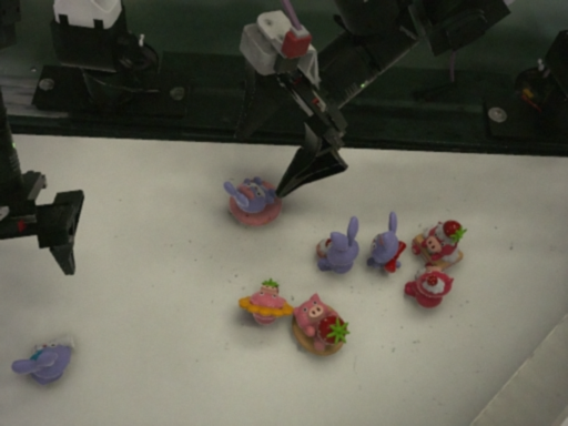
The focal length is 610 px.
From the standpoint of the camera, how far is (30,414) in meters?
0.604

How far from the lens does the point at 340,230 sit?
2.414ft

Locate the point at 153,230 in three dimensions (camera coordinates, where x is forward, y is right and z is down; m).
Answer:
(0.719, -0.155, 0.020)

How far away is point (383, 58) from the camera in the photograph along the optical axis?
0.584m

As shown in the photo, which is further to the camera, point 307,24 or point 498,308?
point 307,24

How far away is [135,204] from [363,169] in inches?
11.45

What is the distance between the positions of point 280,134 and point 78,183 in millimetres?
268

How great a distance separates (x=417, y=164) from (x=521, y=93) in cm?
21.8

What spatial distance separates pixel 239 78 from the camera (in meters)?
0.852

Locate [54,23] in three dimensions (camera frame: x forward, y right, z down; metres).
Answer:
(0.667, -0.252, -0.208)

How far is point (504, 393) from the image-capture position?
22.94 inches

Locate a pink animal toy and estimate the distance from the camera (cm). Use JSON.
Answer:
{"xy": [312, 327], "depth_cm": 63.4}

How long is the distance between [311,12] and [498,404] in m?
0.624

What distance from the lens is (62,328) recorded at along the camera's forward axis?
65.1 cm

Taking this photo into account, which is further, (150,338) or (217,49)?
(217,49)

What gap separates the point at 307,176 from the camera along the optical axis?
642 mm

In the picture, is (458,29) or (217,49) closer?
(458,29)

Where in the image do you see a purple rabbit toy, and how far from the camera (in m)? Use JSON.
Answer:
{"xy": [249, 205], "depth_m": 0.692}

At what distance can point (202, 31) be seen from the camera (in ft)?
2.935
